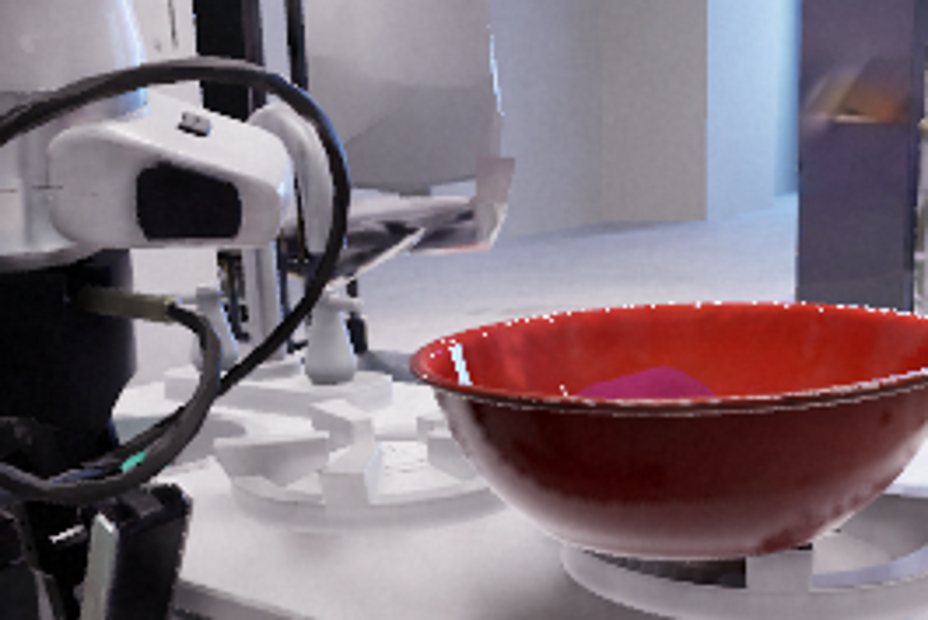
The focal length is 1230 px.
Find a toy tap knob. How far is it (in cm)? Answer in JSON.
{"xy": [334, 369], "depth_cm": 66.9}
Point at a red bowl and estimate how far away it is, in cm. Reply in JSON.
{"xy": [656, 471], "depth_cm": 29.8}
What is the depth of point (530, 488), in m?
0.324
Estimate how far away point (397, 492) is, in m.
0.484
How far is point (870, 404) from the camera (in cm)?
29.2
